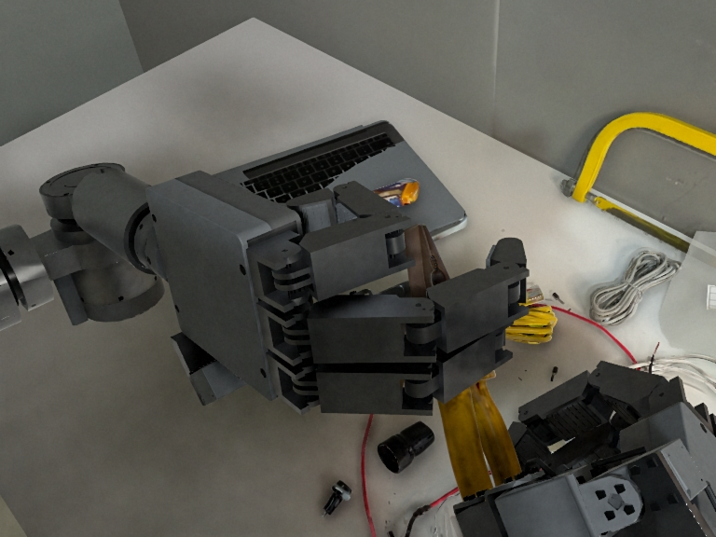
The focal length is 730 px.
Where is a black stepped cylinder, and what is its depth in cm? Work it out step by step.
Location: (397, 448)
Edge pixels: (383, 462), (431, 430)
Size in pixels = √((431 − 383)² + (462 − 430)²) = 58 px
Real size ≈ 4.9 cm
Depth = focal length × real size ÷ size in pixels = 730 × 4.9 ÷ 58 = 61.7 cm
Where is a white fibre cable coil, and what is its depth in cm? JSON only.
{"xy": [676, 360], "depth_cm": 66.5}
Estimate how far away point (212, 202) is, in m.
0.369
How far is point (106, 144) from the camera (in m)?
0.975
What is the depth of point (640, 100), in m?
0.728
